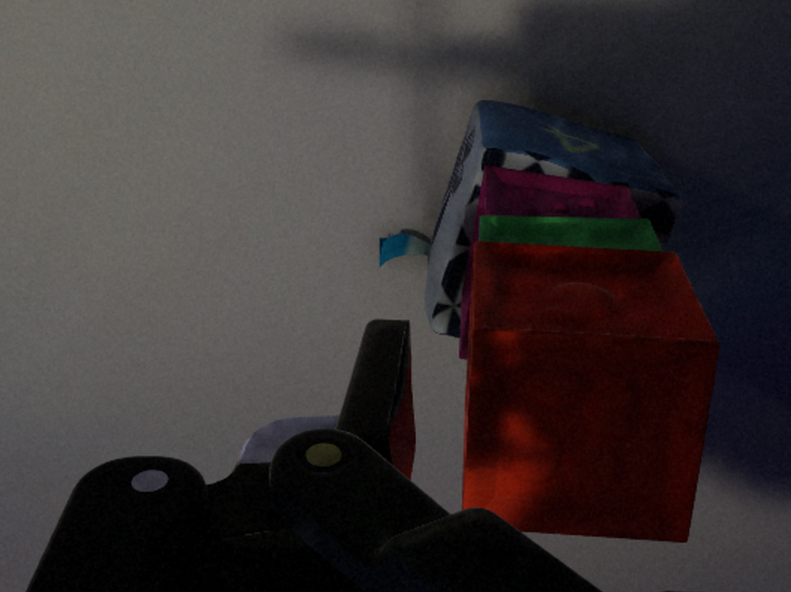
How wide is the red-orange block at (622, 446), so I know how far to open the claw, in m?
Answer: 0.054
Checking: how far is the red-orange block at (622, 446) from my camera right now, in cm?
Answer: 23.5
